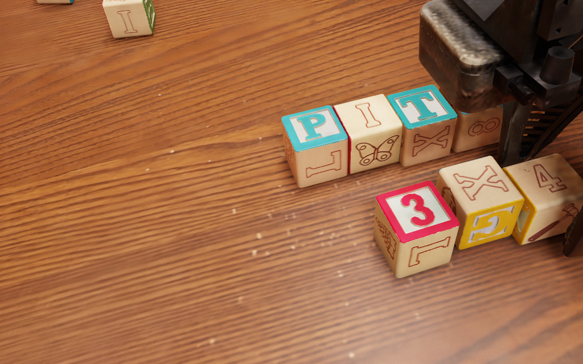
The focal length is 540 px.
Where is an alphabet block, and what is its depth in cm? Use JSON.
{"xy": [315, 137], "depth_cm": 29.0}
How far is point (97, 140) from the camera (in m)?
0.346
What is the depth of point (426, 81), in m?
0.362
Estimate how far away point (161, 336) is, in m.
0.253
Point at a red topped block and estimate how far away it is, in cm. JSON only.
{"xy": [411, 230], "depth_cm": 24.6}
